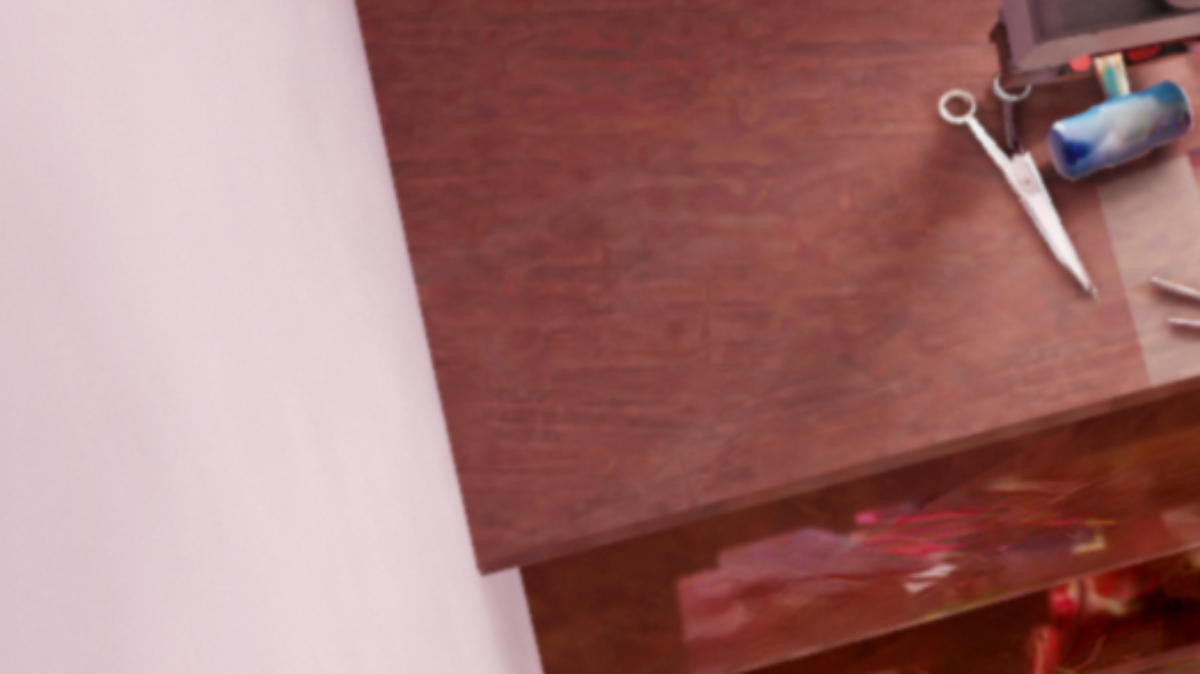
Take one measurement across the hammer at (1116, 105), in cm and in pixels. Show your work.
Actual span ~ 9.2 cm
Edges: (1048, 133), (1174, 83)
Apparent span = sqrt((1174 - 1048)**2 + (133 - 83)**2) = 136 px
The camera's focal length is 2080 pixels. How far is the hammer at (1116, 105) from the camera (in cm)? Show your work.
Distance from the camera = focal length * actual span / apparent span = 2080 * 9.2 / 136 = 140.7 cm
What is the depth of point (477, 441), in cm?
137.8
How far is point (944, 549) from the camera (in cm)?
167.6
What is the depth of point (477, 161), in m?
1.472
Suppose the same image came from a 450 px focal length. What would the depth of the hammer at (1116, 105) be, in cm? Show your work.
Distance from the camera = focal length * actual span / apparent span = 450 * 9.2 / 136 = 30.4 cm
